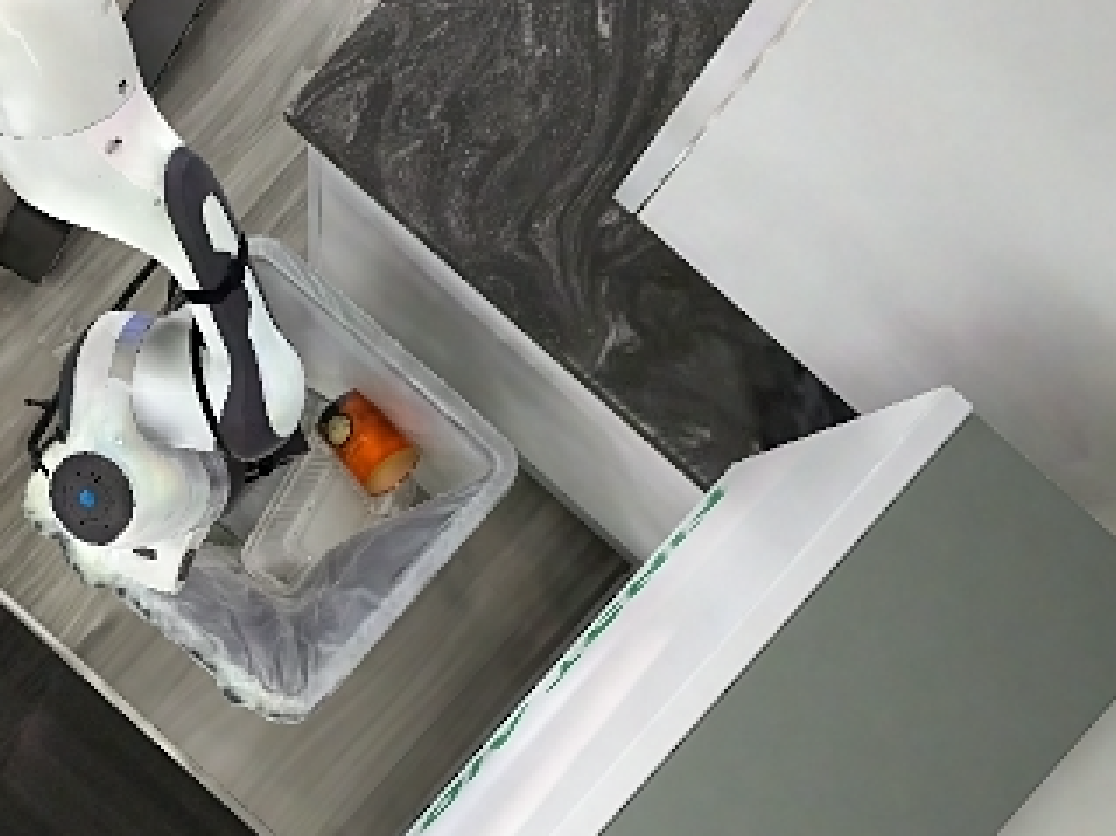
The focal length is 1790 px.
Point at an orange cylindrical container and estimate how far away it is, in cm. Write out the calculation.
Position in the image: (365, 445)
Endpoints: (332, 400), (400, 482)
Span in pixels = sqrt((400 - 332)**2 + (482 - 400)**2) = 107 px
Physical span ~ 12.6 cm
Distance = focal length * physical span / span in pixels = 1790 * 12.6 / 107 = 210.8 cm
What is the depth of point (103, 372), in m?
1.325
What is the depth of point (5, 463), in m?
2.511
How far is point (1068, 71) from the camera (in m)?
0.679
